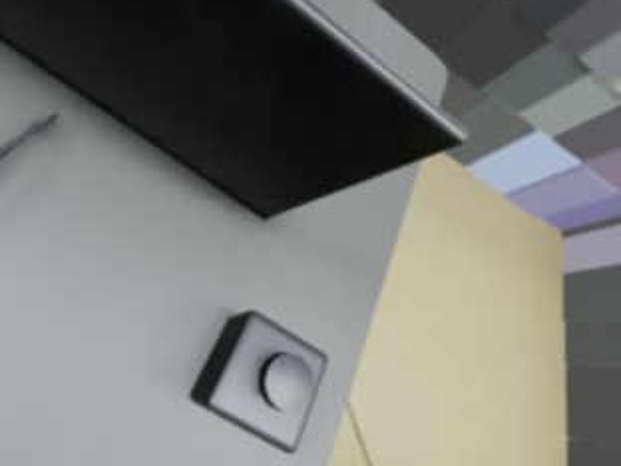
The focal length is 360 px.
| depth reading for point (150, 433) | 26 cm. |
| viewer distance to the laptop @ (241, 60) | 16 cm. |
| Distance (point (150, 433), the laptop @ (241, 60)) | 27 cm. |
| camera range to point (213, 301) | 32 cm. |
